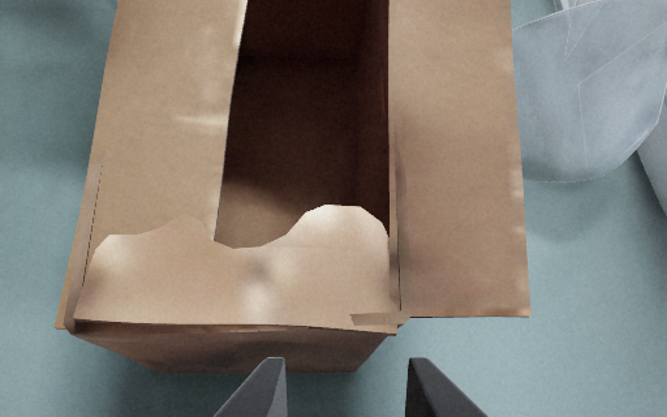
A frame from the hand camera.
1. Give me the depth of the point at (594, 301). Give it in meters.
0.348 meters.
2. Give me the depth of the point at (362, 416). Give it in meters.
0.317 meters.
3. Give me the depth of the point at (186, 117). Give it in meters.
0.221 meters.
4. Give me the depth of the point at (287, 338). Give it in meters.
0.225 meters.
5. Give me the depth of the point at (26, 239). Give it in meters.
0.347 meters.
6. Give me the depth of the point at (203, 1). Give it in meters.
0.241 meters.
